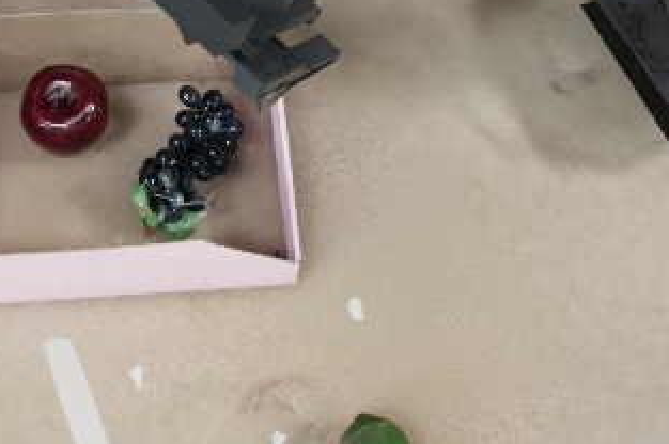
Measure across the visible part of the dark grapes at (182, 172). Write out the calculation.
Actual span ≈ 13.0 cm
Opposite edges: (162, 232), (212, 90)
Span in the image = √((212 - 162)² + (232 - 90)²) = 151 px
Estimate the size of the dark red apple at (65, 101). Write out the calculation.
Actual span ≈ 7.9 cm
Opposite edges: (65, 64), (65, 157)
Span in the image = 157 - 64 = 93 px
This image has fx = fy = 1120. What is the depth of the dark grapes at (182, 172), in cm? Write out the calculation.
Distance from the camera = focal length × actual span / span in the image = 1120 × 13.0 / 151 = 96.4 cm
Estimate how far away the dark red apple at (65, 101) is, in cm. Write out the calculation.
Distance from the camera = focal length × actual span / span in the image = 1120 × 7.9 / 93 = 95.1 cm
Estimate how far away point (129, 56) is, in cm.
99.1
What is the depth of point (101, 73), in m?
1.012
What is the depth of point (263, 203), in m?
0.969
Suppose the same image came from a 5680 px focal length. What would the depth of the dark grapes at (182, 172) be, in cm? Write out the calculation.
Distance from the camera = focal length × actual span / span in the image = 5680 × 13.0 / 151 = 489.0 cm
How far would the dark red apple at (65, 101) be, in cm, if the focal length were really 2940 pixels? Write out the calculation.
Distance from the camera = focal length × actual span / span in the image = 2940 × 7.9 / 93 = 249.7 cm
